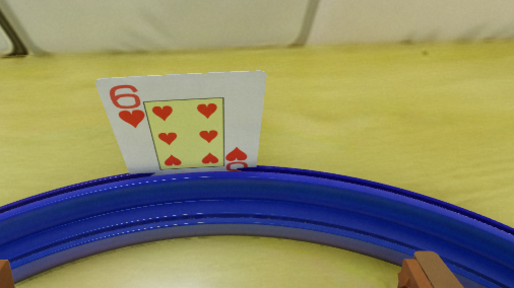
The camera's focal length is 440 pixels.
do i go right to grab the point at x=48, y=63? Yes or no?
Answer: no
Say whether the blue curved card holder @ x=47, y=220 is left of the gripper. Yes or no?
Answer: yes
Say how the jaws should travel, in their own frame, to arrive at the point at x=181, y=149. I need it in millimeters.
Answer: 16 mm to the left, then 28 mm down, then 112 mm forward
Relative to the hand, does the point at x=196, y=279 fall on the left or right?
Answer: left
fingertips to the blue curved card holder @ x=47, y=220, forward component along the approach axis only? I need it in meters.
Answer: 0.114 m
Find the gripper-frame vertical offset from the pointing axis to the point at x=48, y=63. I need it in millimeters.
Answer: 19 mm down
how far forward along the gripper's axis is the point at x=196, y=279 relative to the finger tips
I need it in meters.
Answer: 0.114 m
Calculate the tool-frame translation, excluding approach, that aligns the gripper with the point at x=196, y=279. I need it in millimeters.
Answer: 11 mm to the left, then 103 mm down
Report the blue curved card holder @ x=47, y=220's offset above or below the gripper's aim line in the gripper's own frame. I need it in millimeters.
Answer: 67 mm down
